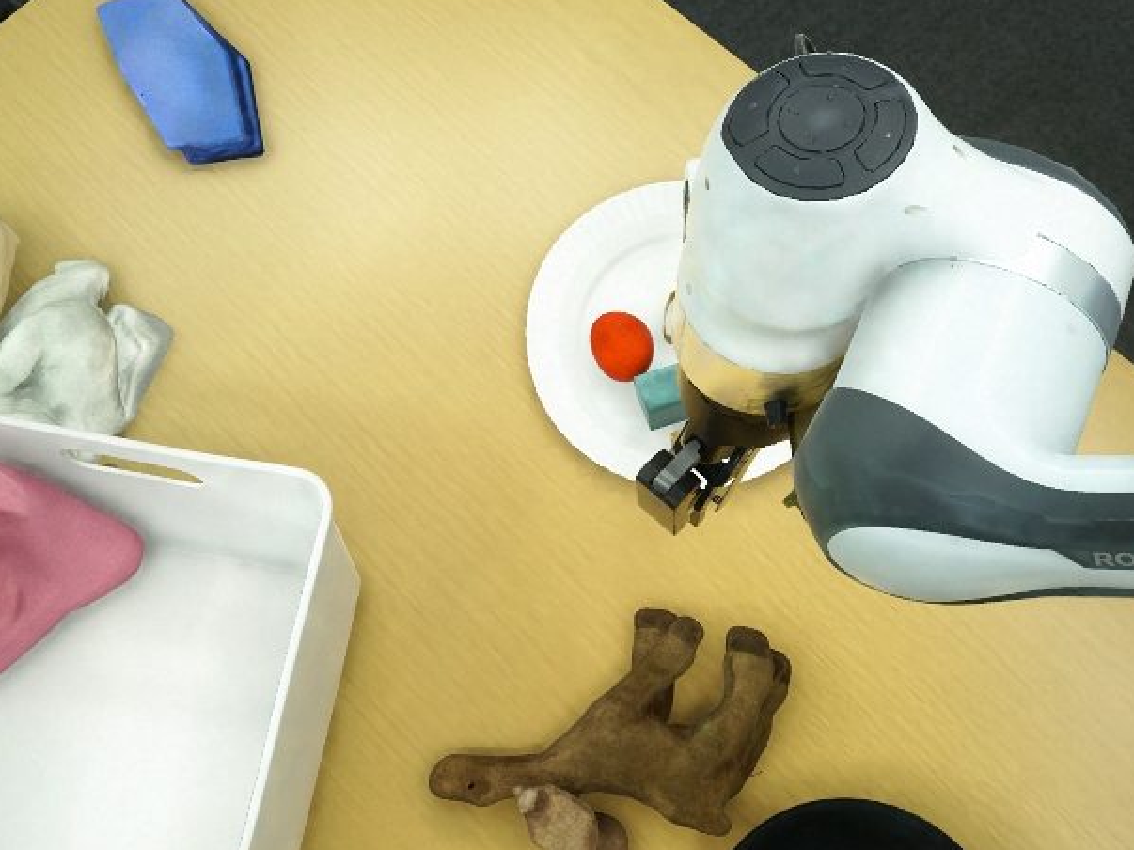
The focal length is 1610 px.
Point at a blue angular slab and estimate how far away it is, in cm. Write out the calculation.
Position in the image: (173, 76)
Edges: (141, 104), (234, 47)
Span in the image = sqrt((234 - 141)^2 + (104 - 47)^2) = 109 px
Physical span: about 8.3 cm
Depth = focal length * physical span / span in the image = 1610 * 8.3 / 109 = 122.6 cm
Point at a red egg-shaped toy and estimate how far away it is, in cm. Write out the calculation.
Position in the image: (617, 360)
Edges: (594, 359), (650, 331)
Span in the image = sqrt((650 - 594)^2 + (359 - 331)^2) = 63 px
Physical span: about 4.2 cm
Depth = focal length * physical span / span in the image = 1610 * 4.2 / 63 = 107.3 cm
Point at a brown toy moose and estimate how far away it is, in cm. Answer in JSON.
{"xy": [755, 683], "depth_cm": 95.6}
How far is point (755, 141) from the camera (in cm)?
59.9
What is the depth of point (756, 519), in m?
1.05
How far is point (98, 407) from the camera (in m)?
1.10
